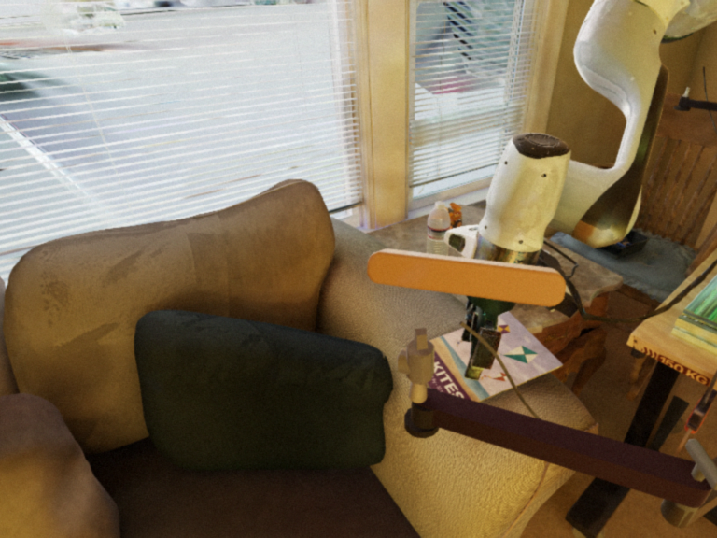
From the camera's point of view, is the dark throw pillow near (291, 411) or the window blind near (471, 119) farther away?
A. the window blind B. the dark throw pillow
A
